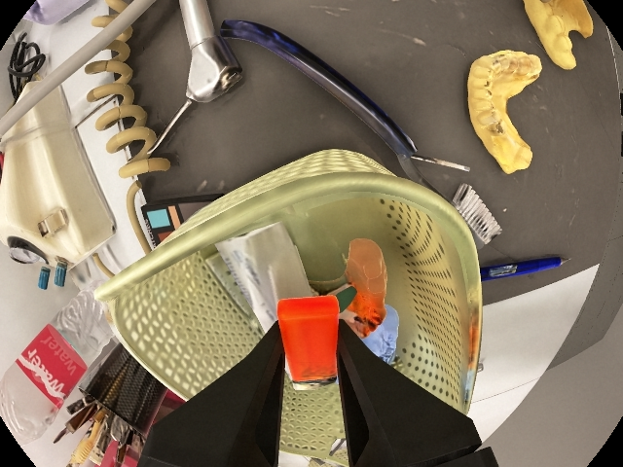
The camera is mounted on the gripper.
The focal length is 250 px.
When the tan coiled hose @ (117,142) and the hand tools @ (121,430) are compared by camera distance, the farther is the hand tools.
The distance of the blue toothbrush @ (381,125) from the light grey hose @ (135,14) is about 5.6 inches.
The distance from the camera to the orange lighter @ (318,335) is 3.6 inches.
